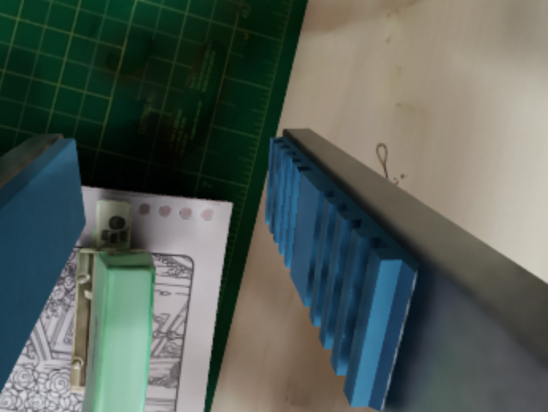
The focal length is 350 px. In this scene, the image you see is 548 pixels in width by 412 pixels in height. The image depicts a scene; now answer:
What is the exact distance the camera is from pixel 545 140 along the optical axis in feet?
0.809

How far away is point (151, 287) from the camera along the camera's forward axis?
0.394 ft

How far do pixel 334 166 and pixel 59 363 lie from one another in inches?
6.48

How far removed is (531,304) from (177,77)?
16.0cm

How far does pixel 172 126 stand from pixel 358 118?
0.100 meters

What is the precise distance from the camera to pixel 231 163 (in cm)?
17.5

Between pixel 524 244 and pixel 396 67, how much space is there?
12.5 cm

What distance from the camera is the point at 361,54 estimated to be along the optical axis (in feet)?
0.654

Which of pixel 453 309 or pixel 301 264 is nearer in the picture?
pixel 453 309

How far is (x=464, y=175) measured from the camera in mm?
229

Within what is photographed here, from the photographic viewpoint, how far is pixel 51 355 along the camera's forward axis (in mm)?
150

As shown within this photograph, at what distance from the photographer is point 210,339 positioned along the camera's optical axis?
17.5 centimetres

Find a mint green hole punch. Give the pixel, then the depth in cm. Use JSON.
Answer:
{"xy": [127, 336], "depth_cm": 11.8}

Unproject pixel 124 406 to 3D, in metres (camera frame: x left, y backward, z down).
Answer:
(0.054, -0.120, 0.069)

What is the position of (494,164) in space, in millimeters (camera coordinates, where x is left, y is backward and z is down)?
(-115, -236, -27)

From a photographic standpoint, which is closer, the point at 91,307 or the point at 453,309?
the point at 453,309

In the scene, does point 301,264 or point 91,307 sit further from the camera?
point 91,307

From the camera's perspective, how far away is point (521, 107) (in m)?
0.239
